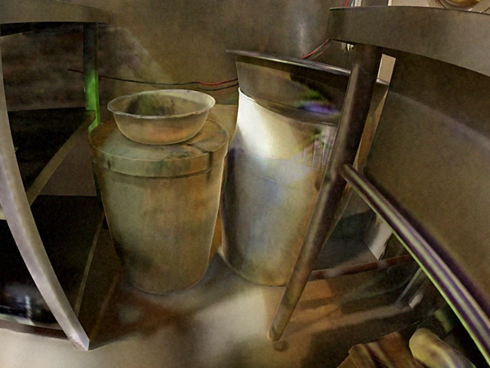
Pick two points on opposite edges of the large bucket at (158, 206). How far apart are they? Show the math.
Physical span ≈ 30.7 cm
Edge pixels: (103, 206), (219, 205)
Apparent span = √((219 - 103)² + (206 - 205)²) = 116 px
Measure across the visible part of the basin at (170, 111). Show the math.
Physical span ≈ 22.2 cm
Edge pixels: (114, 119), (208, 114)
Apparent span = √((208 - 114)² + (119 - 114)²) = 94 px
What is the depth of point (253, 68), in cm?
58.0
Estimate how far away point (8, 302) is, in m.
0.514
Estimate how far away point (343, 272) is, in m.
0.589
